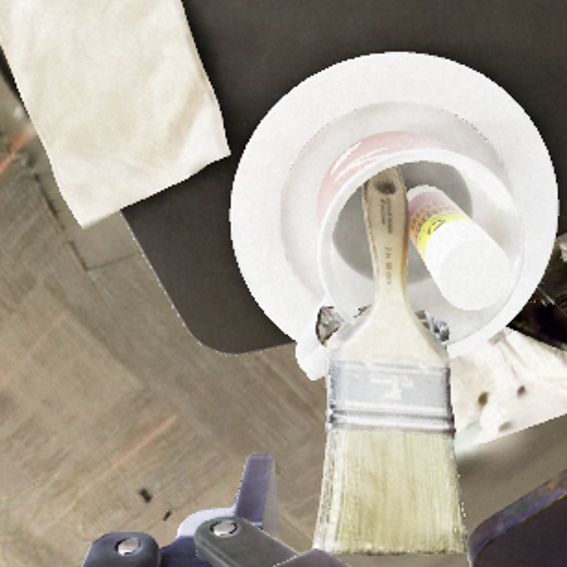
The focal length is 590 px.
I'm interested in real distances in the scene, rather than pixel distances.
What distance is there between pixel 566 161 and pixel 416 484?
22.2 centimetres

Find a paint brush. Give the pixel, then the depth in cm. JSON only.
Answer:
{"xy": [370, 398], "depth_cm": 24.4}

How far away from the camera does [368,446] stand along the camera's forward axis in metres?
0.234

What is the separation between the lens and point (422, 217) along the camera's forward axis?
0.279m

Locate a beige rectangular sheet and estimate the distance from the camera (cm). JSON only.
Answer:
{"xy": [143, 67], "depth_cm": 31.8}

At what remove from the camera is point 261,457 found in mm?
147

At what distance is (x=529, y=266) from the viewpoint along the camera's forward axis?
0.340m

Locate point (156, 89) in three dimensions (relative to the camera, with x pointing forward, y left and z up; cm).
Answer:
(32.4, 7.4, 11.1)

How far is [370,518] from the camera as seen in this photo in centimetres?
22.2

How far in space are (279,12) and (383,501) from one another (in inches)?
10.20

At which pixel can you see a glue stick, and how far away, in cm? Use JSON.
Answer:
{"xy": [431, 207], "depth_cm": 28.1}

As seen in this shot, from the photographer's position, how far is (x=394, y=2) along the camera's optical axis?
30.7 centimetres

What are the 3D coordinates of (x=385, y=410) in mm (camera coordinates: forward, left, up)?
(242, -42, -53)

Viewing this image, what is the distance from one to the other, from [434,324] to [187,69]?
0.192 metres

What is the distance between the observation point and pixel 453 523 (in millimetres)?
226

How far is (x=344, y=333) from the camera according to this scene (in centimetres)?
25.7
